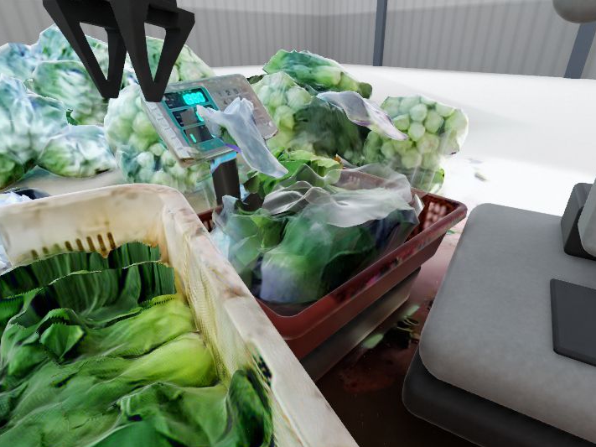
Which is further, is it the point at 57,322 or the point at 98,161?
the point at 98,161

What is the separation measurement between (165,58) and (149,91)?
32 mm

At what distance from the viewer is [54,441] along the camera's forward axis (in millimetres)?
248

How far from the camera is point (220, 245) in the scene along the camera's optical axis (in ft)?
1.89

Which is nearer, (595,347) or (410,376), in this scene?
(595,347)

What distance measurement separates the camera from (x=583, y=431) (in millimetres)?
338

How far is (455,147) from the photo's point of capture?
1.06 m

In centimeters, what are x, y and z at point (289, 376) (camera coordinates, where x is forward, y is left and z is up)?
(19.4, 0.4, -8.5)

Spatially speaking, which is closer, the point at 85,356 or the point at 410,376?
the point at 85,356

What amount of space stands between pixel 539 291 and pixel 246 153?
16.68 inches

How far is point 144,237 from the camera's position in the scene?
45.8cm

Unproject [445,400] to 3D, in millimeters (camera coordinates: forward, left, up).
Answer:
(418, -183, -219)

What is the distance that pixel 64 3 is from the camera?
0.28 m

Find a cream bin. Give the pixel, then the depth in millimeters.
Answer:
(75, 222), 425 millimeters

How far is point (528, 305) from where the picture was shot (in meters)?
0.43

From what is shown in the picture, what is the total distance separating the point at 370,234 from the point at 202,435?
33.4 cm

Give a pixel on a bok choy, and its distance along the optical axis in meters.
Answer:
[162,317], 0.381 meters

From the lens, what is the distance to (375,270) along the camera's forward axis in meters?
0.48

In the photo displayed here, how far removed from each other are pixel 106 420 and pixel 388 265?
1.200 ft
